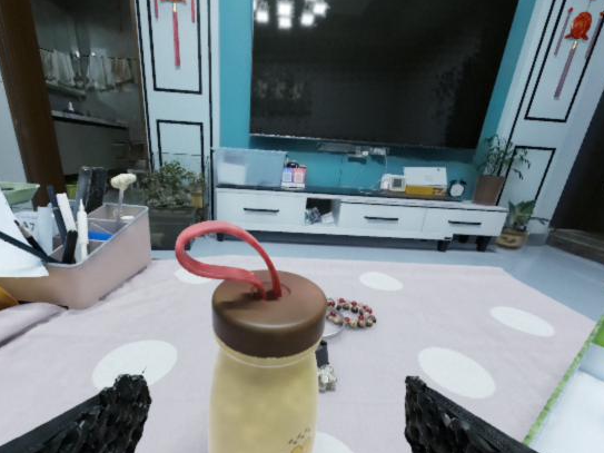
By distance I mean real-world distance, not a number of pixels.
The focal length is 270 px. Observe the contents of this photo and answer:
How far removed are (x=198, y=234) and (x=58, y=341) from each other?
0.30 metres

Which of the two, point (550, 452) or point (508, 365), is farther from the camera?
point (508, 365)

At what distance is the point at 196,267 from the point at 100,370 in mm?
234

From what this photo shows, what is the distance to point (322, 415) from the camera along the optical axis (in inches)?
8.69

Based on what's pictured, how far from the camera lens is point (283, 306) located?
5.08 inches

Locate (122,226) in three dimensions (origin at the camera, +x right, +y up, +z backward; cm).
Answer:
(-28.7, -0.5, -39.8)

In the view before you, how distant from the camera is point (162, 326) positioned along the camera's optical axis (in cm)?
30.4

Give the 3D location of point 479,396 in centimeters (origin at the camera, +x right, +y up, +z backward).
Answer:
(16.7, -16.8, -26.5)

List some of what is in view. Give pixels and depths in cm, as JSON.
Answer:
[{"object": "dark pencil", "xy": [39, 255], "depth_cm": 28.6}, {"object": "yellow drinking bottle", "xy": [241, 417], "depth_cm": 12.6}]

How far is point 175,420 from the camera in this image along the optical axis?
198 mm

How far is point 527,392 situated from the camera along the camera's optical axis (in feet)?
0.91

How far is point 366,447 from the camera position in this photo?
200mm

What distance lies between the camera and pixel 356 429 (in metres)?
0.21

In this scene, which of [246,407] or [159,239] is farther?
[159,239]

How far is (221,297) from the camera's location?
0.13 metres

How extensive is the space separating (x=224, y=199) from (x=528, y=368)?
1709 millimetres

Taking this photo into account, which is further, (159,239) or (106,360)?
(159,239)

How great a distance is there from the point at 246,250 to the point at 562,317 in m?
1.53
